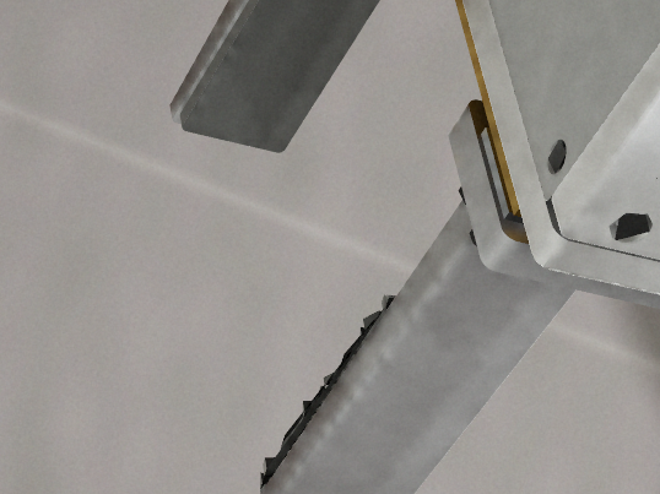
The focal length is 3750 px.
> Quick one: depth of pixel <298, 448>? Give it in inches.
21.8 inches.
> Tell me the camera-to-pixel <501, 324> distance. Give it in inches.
21.0 inches.
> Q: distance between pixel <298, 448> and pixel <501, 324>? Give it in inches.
1.6 inches.
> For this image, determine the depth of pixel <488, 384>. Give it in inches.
21.4 inches.
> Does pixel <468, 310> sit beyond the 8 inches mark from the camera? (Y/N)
Y.
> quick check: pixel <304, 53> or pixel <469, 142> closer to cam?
Pixel <469, 142>.
